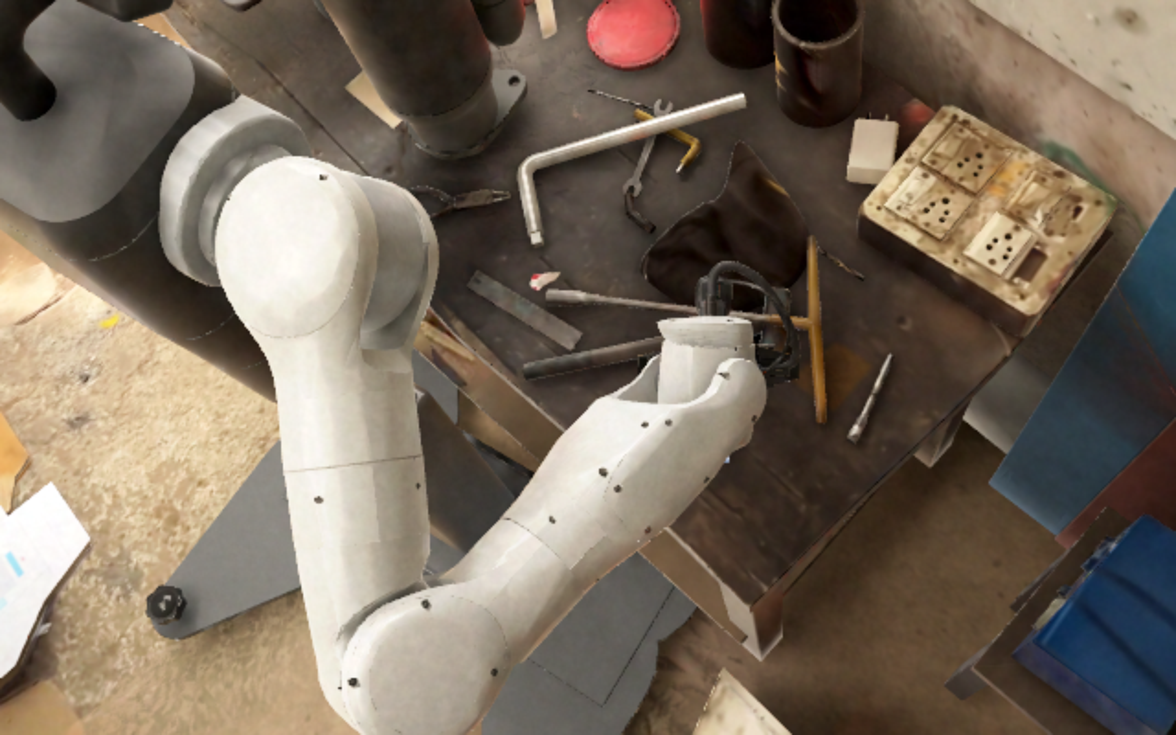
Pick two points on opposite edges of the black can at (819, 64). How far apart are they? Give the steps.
Real size ≈ 8.9 cm
Opposite edges: (775, 64), (861, 64)
Size in the image = 861 − 775 = 86 px
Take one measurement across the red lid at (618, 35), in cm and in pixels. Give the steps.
Real size ≈ 11.0 cm
Opposite edges: (586, 35), (679, 35)
Size in the image = 679 − 586 = 93 px
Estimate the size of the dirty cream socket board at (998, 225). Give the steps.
Real size ≈ 20.3 cm
Opposite edges: (896, 163), (1073, 271)
Size in the image = √((1073 − 896)² + (271 − 163)²) = 207 px
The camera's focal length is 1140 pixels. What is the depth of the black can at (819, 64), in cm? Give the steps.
Distance from the camera = focal length × real size / size in the image = 1140 × 8.9 / 86 = 118.0 cm
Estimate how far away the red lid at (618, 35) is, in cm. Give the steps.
Distance from the camera = focal length × real size / size in the image = 1140 × 11.0 / 93 = 134.8 cm
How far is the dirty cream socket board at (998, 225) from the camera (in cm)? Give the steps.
Distance from the camera = focal length × real size / size in the image = 1140 × 20.3 / 207 = 111.8 cm
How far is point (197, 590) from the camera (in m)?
1.924
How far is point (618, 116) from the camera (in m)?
1.309
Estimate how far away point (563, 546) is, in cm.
79.1
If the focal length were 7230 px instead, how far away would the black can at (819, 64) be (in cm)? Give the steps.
Distance from the camera = focal length × real size / size in the image = 7230 × 8.9 / 86 = 748.2 cm
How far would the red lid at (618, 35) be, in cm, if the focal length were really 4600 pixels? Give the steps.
Distance from the camera = focal length × real size / size in the image = 4600 × 11.0 / 93 = 544.1 cm
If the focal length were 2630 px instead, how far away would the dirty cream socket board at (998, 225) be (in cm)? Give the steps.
Distance from the camera = focal length × real size / size in the image = 2630 × 20.3 / 207 = 257.9 cm
